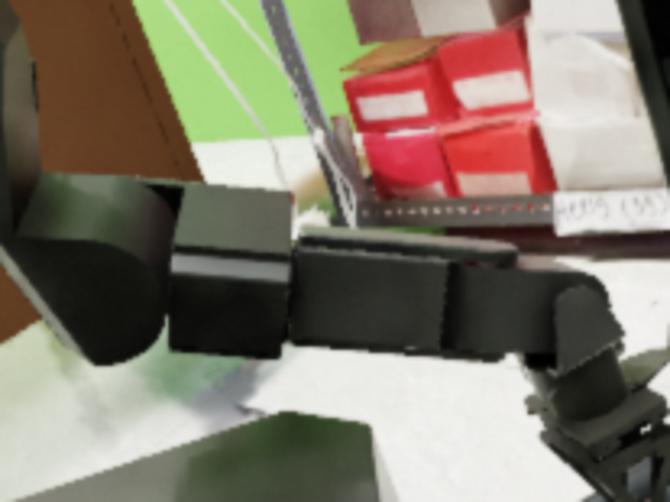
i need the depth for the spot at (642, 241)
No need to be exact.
about 1.6 metres
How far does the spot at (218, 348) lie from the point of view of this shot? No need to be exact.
about 0.8 metres
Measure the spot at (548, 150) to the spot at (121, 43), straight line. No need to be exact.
about 0.6 metres
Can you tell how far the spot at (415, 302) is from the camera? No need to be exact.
about 0.8 metres
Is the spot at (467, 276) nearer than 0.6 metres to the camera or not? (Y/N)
N
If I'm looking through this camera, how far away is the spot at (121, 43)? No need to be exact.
about 1.8 metres
